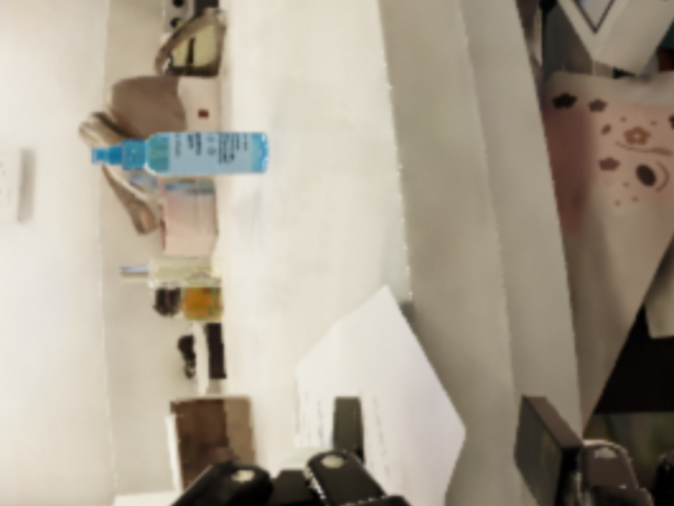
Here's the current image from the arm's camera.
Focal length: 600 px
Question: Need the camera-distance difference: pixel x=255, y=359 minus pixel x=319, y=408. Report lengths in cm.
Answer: 21.4 cm

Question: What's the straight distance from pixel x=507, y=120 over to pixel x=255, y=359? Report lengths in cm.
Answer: 31.5 cm

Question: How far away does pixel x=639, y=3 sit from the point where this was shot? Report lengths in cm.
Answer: 23.7 cm

